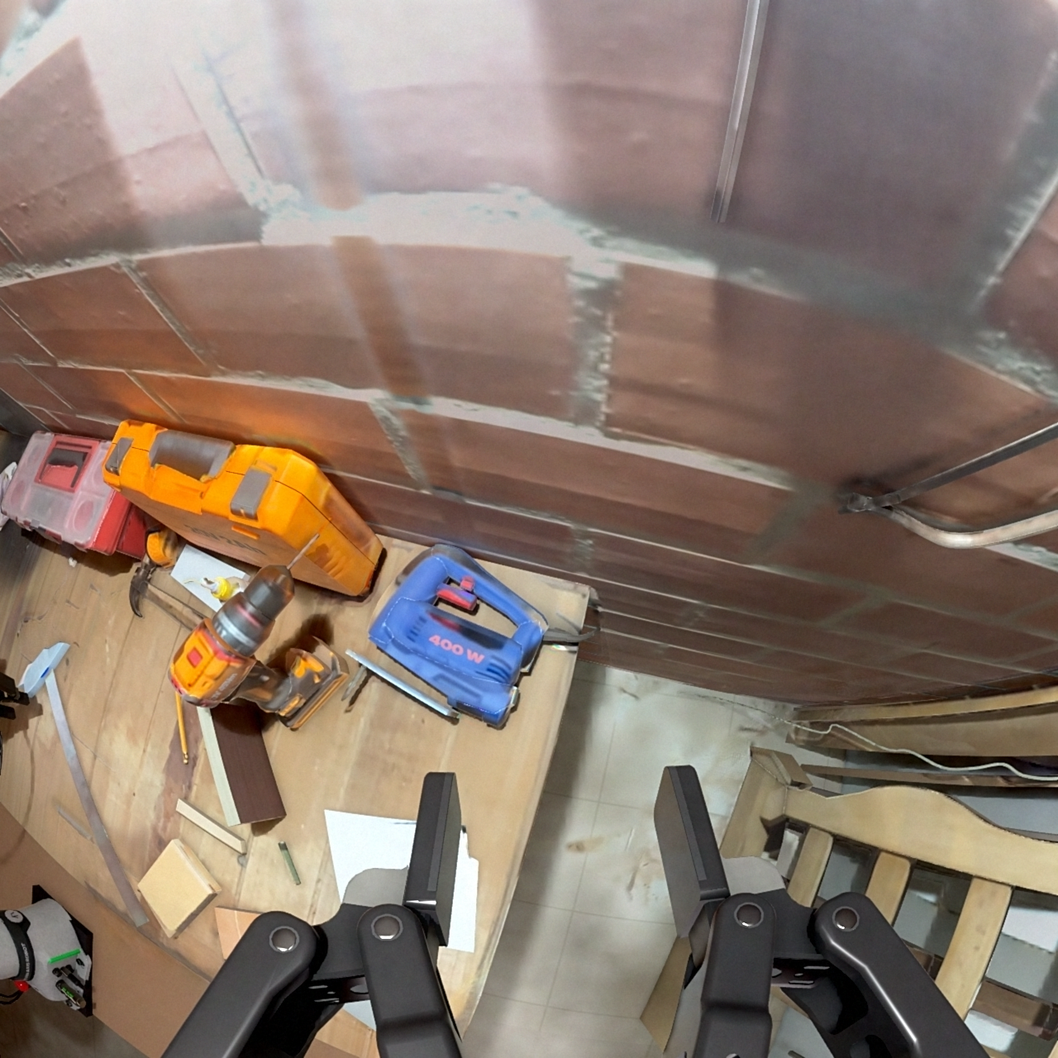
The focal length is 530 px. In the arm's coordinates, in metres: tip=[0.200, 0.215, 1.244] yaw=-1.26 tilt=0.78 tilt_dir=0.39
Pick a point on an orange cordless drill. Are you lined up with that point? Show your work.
Orange cordless drill: at (202, 683)
Where the gripper would land if it went straight down: (566, 743)
Gap right in the image ~ -0.332 m
Gap up in the image ~ 0.038 m
Image right, in the arm's axes = (cos(yaw), sin(yaw)) = (cos(-1.26), sin(-1.26)) = (0.306, -0.952)
Image up, in the arm's axes = (-sin(yaw), cos(yaw)) = (0.952, 0.306)
Move = gap right * image right + gap up * image up = -0.332 * (0.306, -0.952) + 0.038 * (0.952, 0.306) = (-0.065, 0.328) m
Target = tip + move = (0.200, 0.215) + (-0.065, 0.328) = (0.135, 0.543) m
Distance to move = sqrt((-0.065)**2 + 0.328**2) = 0.334 m
Lined up (within 0.02 m)? 0.334 >= 0.02, so no
